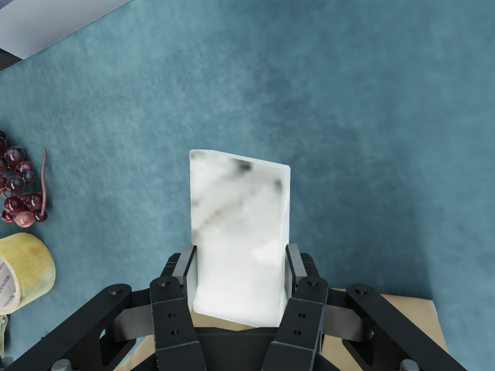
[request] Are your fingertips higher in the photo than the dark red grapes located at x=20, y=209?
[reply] no
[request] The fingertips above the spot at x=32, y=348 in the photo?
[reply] yes
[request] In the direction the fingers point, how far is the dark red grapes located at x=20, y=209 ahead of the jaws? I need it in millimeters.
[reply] 228 mm
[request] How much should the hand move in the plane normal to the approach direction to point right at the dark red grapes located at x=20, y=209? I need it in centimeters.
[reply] left by 26.9 cm; down by 4.8 cm
